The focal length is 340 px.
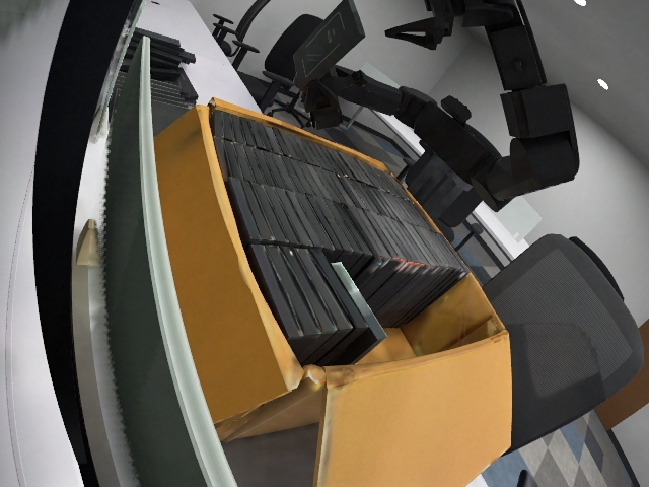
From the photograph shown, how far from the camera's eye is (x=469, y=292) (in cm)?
56.0

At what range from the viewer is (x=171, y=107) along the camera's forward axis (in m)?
0.681

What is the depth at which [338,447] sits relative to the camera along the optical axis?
0.735 feet

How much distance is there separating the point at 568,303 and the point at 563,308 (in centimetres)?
1.7

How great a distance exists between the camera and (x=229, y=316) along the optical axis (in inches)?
10.10

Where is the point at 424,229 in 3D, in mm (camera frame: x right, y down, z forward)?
(176, -24, 577)

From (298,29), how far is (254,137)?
6.712ft

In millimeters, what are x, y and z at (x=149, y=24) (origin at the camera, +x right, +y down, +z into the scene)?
(-888, -1109, 1295)

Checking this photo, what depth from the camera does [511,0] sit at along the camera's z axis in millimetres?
343

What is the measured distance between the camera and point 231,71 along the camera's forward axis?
4.451ft

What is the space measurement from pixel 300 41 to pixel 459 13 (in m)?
1.934

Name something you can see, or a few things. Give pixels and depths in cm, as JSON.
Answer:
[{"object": "glass divider", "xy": [134, 409], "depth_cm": 12.4}, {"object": "standing black box", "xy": [306, 260], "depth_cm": 32.0}]

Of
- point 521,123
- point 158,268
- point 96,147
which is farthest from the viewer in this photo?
point 96,147

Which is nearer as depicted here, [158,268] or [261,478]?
[158,268]

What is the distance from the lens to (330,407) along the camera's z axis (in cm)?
22.1

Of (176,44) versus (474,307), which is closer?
(474,307)

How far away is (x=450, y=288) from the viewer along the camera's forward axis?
0.589m

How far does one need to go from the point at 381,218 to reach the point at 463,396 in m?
0.275
